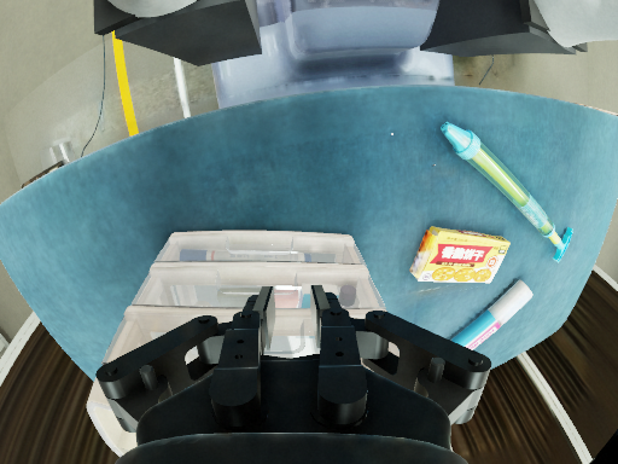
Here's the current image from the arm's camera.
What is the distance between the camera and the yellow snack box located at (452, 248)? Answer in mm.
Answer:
Its depth is about 310 mm.
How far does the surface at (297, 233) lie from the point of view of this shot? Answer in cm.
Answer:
29.2 cm from the camera.
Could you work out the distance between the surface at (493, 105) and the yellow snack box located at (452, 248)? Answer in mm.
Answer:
189 mm
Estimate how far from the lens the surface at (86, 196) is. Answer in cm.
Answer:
Approximately 24.5 cm.
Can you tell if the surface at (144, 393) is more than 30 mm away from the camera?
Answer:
yes
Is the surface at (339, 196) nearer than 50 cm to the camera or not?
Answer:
yes
